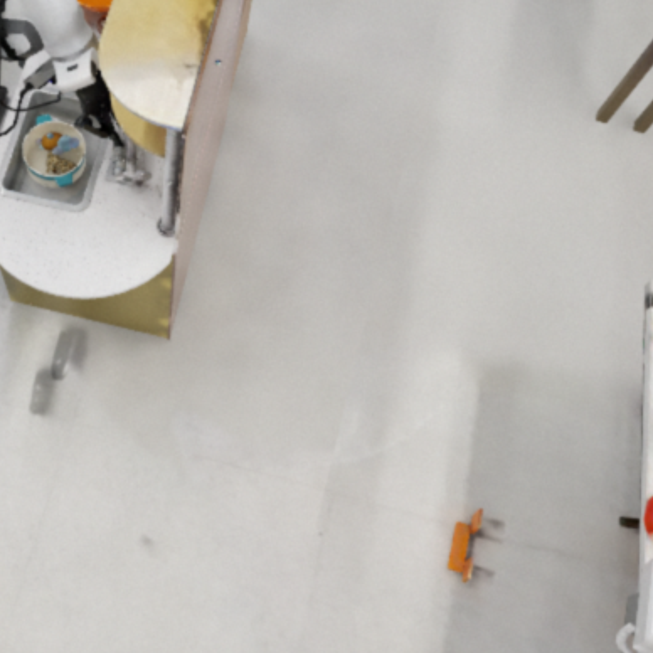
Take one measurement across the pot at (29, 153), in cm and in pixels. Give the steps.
True size ≈ 13.4 cm
Edge pixels: (41, 185), (67, 122)
Size in the image = sqrt((67 - 41)^2 + (185 - 122)^2) = 68 px
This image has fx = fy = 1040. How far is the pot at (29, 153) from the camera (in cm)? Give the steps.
Depth = focal length * true size / size in the image = 1040 * 13.4 / 68 = 204.9 cm
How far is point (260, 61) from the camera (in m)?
2.79
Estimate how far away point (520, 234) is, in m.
2.62
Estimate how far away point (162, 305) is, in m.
2.29
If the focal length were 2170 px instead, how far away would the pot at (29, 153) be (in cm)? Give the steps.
Depth = focal length * true size / size in the image = 2170 * 13.4 / 68 = 427.6 cm
